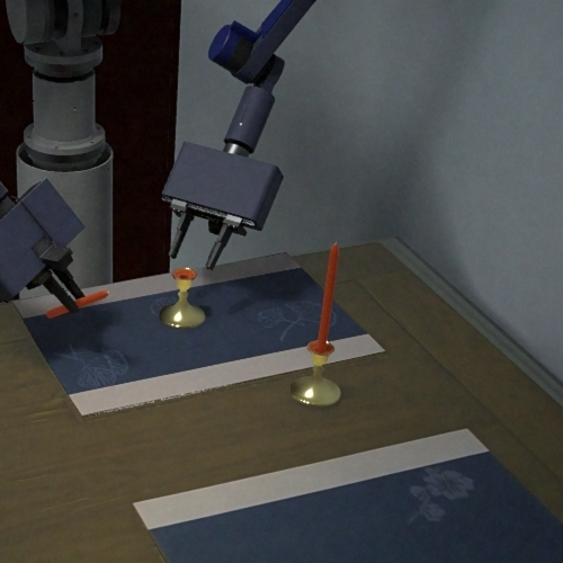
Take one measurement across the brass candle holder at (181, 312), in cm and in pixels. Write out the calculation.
True size ≈ 8.5 cm
Edge pixels: (181, 267), (181, 328)
Apparent size = 328 - 267 = 61 px
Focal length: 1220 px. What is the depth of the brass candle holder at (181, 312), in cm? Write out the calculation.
Distance = focal length × true size / apparent size = 1220 × 8.5 / 61 = 170.0 cm
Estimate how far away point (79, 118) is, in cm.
196.0
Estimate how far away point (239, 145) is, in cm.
170.9
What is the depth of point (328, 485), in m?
1.45
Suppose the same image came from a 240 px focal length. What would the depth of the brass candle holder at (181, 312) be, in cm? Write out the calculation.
Distance = focal length × true size / apparent size = 240 × 8.5 / 61 = 33.4 cm
